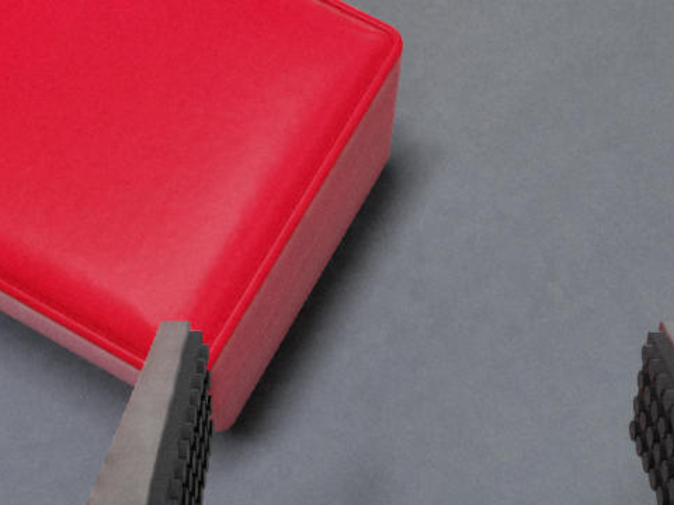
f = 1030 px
**Question:** Depth estimate for the point at (111,160), please. Roughly is fine.
**Answer:** 9 inches

**Question:** Which has the larger distance to the camera, the point at (648,209) or the point at (127,197)?
**Answer:** the point at (648,209)

**Question:** Find the distance between the point at (208,96) and the camera. Roughly is fine.
**Answer:** 9 inches

**Question:** is the point at (521,413) further away than 15 inches from cam
(yes/no)
**Answer:** no

**Question:** Is the point at (639,178) farther from the camera than the point at (106,84), or is it the other way around?
**Answer:** the point at (639,178)

**Question:** how far the point at (208,96) from the point at (639,178)
Roughly is fine.
**Answer:** 6 inches

